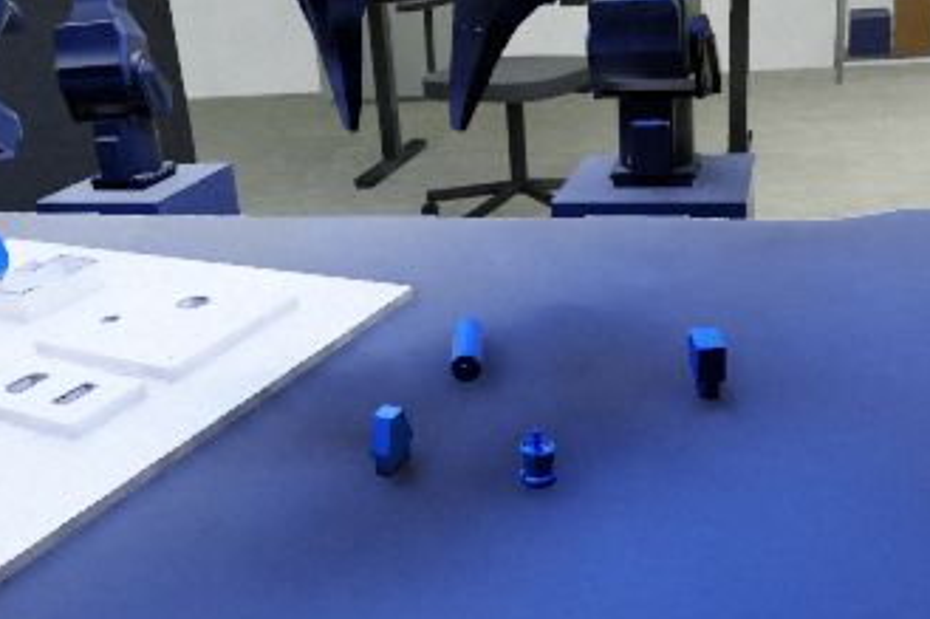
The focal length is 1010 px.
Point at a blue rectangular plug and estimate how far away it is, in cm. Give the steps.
Pixel: (710, 349)
Edge pixels: (708, 327), (708, 400)
Span in the image = 400 − 327 = 73 px
Physical span ≈ 3.2 cm
Depth = focal length × physical span / span in the image = 1010 × 3.2 / 73 = 44.3 cm
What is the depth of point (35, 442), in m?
0.476
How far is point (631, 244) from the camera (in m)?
0.655
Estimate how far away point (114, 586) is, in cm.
37.3
